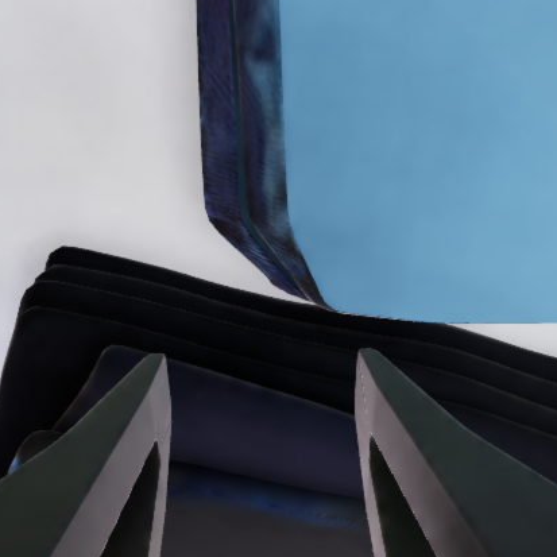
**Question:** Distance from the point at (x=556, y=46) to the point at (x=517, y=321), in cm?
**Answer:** 8.1 cm

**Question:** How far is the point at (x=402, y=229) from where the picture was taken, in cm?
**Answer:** 15.9 cm

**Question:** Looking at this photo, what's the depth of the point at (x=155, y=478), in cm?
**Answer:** 10.3 cm

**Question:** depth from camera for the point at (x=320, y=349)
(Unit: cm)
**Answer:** 19.0 cm

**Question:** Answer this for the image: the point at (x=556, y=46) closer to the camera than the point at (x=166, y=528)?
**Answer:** Yes

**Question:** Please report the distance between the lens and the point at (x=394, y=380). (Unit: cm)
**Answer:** 9.7 cm

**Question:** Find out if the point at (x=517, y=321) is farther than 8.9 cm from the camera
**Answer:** Yes

